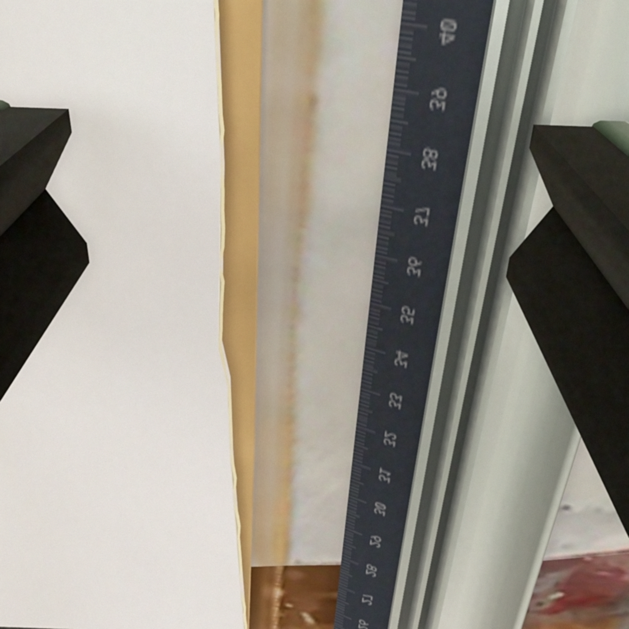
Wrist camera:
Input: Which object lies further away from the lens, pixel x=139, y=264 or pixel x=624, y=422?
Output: pixel x=139, y=264
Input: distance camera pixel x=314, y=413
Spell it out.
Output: one hundred forty-nine millimetres
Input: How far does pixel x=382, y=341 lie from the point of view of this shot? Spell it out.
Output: one hundred thirty-eight millimetres
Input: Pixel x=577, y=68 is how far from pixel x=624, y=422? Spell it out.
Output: sixty-four millimetres
